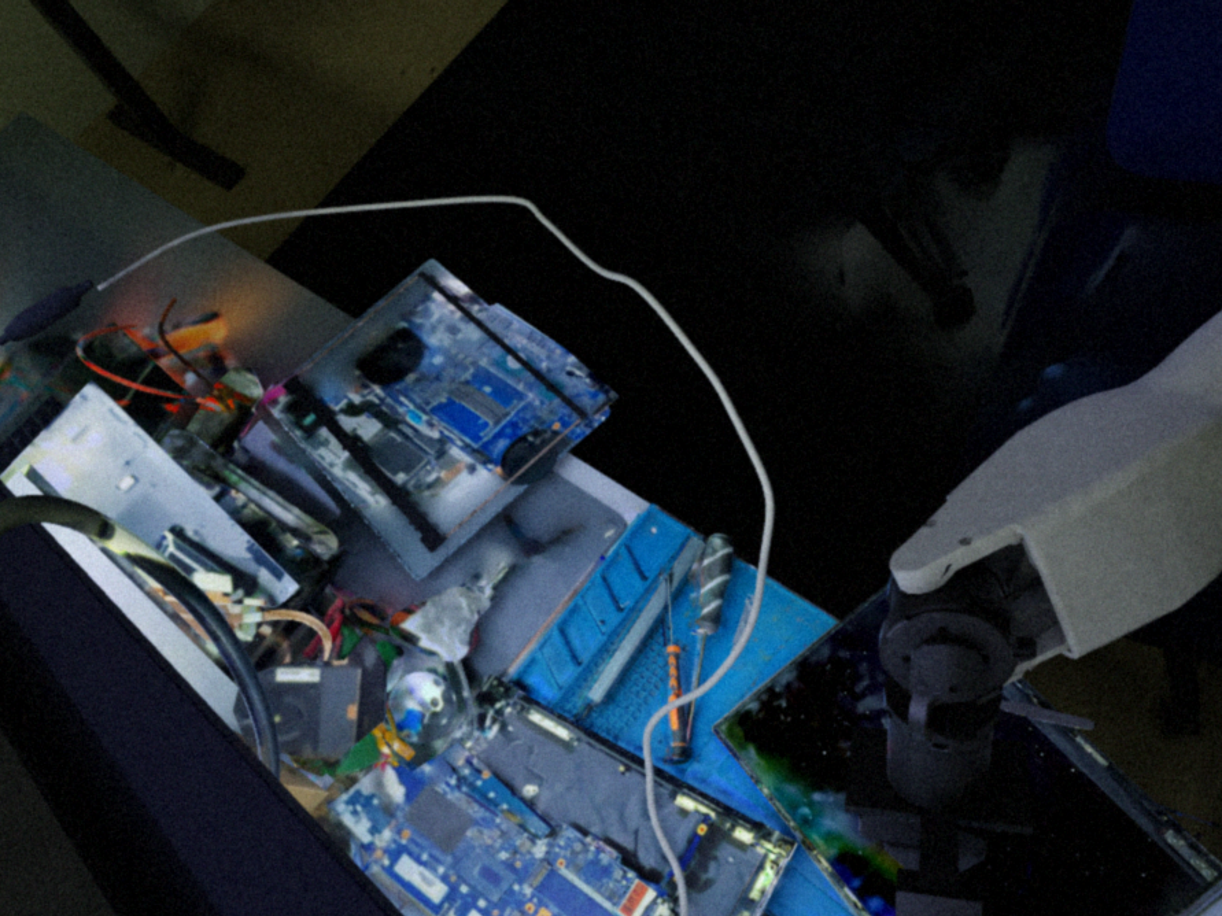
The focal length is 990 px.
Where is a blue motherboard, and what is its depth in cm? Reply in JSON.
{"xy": [560, 905], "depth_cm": 77.8}
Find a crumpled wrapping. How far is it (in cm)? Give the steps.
Pixel: (445, 619)
Edges: (421, 653), (452, 588)
Size in pixels = √((452 − 421)² + (653 − 588)²) = 72 px
Physical size ≈ 6.9 cm
Depth = focal length × physical size ÷ size in pixels = 990 × 6.9 ÷ 72 = 94.9 cm
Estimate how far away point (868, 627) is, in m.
0.83
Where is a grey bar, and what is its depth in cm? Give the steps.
Pixel: (646, 616)
Edges: (582, 718), (667, 588)
Size in pixels = √((667 − 582)² + (718 − 588)²) = 155 px
Physical size ≈ 13.8 cm
Depth = focal length × physical size ÷ size in pixels = 990 × 13.8 ÷ 155 = 88.1 cm
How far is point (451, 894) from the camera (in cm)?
81.4
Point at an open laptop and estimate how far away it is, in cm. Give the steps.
Pixel: (372, 383)
Edges: (371, 459), (497, 344)
Size in pixels = √((497 − 371)² + (459 − 344)²) = 171 px
Physical size ≈ 18.5 cm
Depth = focal length × physical size ÷ size in pixels = 990 × 18.5 ÷ 171 = 107.1 cm
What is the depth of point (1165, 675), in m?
1.46
